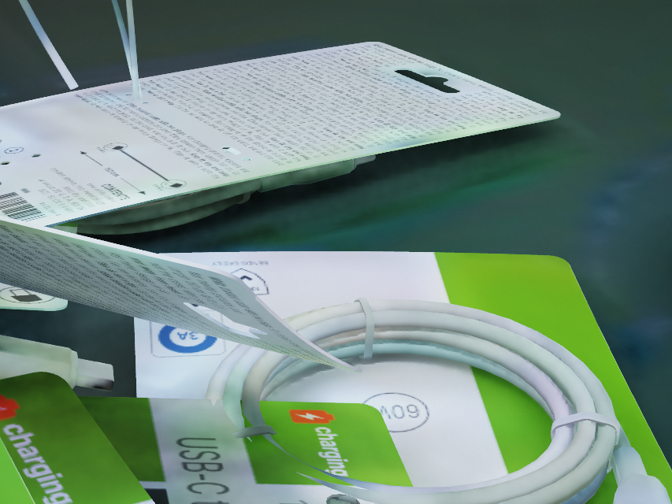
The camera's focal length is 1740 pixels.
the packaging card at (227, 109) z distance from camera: 49.7 cm
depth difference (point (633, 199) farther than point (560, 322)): 7.6 cm
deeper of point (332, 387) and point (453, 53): point (453, 53)
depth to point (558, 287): 39.1 cm
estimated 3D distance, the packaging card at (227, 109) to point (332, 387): 16.4 cm
